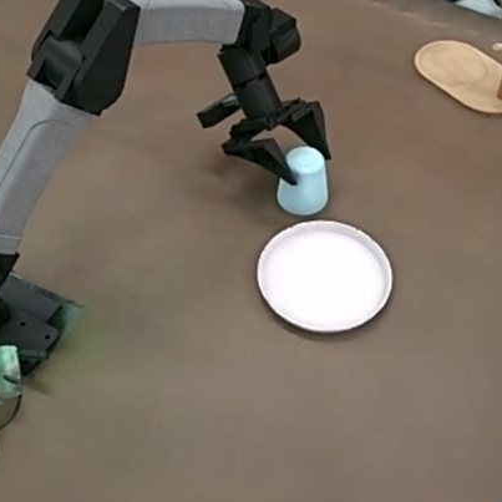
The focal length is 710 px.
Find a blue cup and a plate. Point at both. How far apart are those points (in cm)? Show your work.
Blue cup: at (302, 196), depth ≈ 103.5 cm
Plate: at (328, 298), depth ≈ 96.4 cm
Gap in the image plane ≈ 14.6 cm
Depth gap = 103.5 − 96.4 = 7.1 cm
Total distance = √(gap in the image plane² + depth gap²) = √(14.6² + 7.1²) = 16.2 cm
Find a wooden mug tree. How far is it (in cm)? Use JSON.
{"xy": [491, 81], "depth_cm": 125.9}
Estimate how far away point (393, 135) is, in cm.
117.7
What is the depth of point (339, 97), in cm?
123.5
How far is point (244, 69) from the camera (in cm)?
97.8
